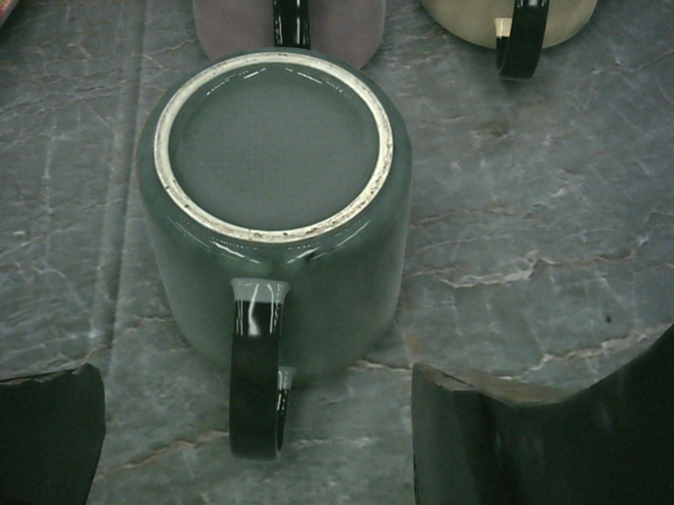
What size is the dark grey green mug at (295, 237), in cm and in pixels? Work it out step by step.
True size ≈ 11.5 cm
Edge pixels: (239, 50), (336, 373)
Size in the image = sqrt((336 - 239)^2 + (373 - 50)^2) = 337 px
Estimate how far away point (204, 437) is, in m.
0.282
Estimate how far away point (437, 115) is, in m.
0.355
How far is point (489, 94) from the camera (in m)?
0.361
